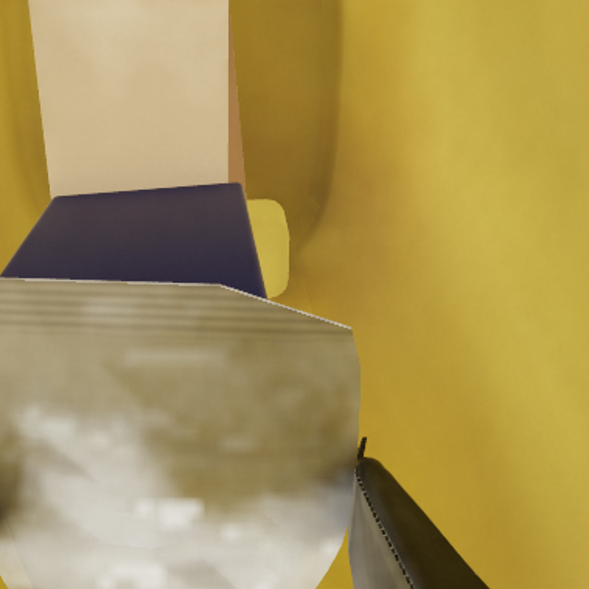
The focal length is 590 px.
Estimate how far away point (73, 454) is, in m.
0.086
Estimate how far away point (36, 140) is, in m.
0.341
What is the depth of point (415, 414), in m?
0.192
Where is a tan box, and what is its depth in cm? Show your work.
Location: (111, 50)
Opposite edges: (39, 95), (228, 78)
Size in the image = √((228 − 39)² + (95 − 78)²) = 190 px
Real size ≈ 5.7 cm
Depth = focal length × real size ÷ size in the image = 590 × 5.7 ÷ 190 = 17.7 cm
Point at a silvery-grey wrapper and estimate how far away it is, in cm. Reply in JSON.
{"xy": [250, 404], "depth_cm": 8.2}
